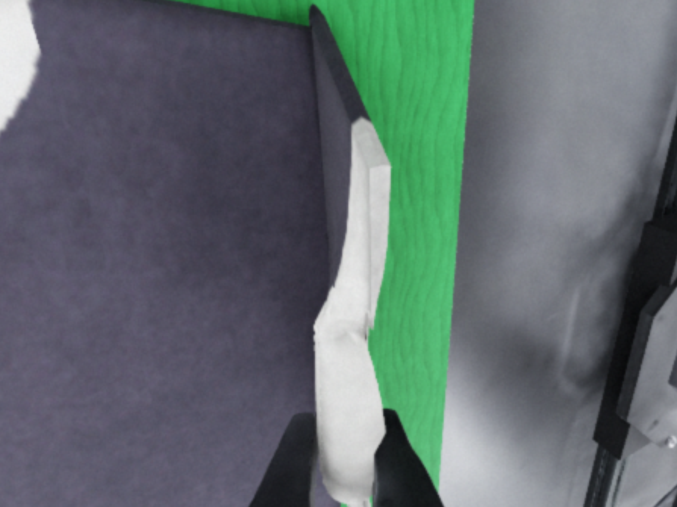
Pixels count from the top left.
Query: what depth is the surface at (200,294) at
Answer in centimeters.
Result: around 14.8 cm
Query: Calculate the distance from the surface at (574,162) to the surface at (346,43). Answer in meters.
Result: around 0.218 m
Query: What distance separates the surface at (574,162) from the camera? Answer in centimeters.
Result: around 31.6 cm
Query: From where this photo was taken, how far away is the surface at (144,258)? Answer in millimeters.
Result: around 138 mm
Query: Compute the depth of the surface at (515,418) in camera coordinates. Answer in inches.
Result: around 15.6 in
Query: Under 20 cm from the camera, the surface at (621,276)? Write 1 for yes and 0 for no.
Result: 0
